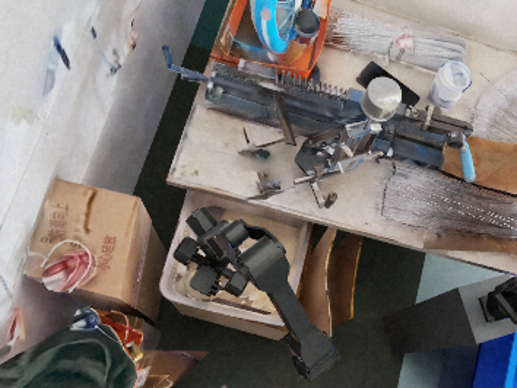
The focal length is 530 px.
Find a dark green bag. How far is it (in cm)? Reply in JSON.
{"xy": [38, 378], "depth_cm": 109.0}
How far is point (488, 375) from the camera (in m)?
1.54
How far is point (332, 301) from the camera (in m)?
1.56
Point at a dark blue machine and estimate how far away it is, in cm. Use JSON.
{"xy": [364, 117], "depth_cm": 121.6}
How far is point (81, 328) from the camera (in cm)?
119.1
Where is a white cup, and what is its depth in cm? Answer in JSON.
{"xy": [444, 94], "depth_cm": 128.7}
